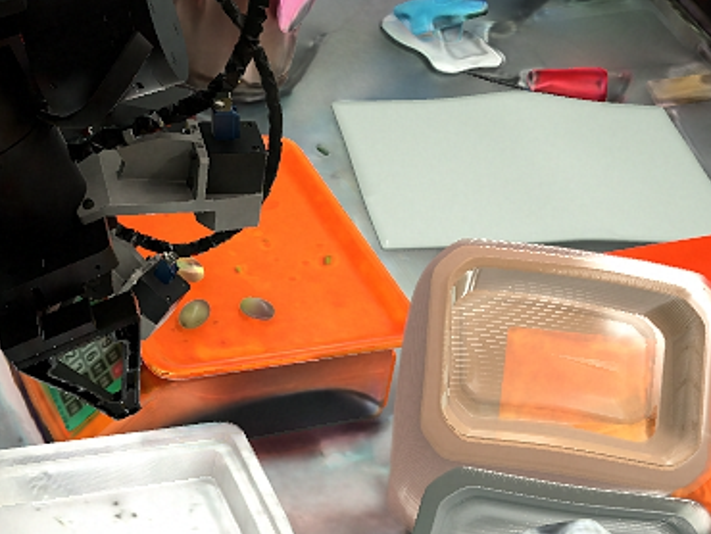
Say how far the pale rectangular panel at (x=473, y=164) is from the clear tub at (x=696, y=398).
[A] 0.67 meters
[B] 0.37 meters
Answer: A
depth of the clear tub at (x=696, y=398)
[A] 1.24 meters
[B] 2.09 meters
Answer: A
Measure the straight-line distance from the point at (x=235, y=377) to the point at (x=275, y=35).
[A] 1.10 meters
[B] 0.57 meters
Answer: B
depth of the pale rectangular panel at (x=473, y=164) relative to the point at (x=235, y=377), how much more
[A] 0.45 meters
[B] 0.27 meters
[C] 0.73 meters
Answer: A
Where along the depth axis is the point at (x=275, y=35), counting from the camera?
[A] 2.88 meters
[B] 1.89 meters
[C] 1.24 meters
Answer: B
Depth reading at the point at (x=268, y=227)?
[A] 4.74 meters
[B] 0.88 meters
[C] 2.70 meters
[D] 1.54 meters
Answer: D
